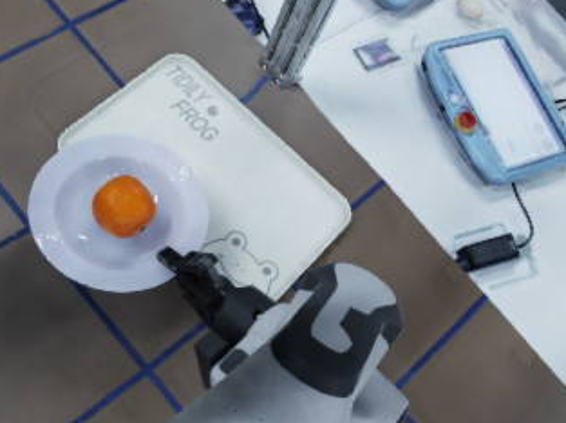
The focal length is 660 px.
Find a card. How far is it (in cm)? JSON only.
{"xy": [367, 56], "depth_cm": 123.7}
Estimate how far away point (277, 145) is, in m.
1.015
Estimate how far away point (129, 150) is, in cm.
86.1
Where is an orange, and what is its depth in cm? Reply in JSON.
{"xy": [120, 219], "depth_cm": 78.7}
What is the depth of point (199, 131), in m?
0.994
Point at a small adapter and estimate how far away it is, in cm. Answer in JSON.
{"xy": [505, 244], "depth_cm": 113.7}
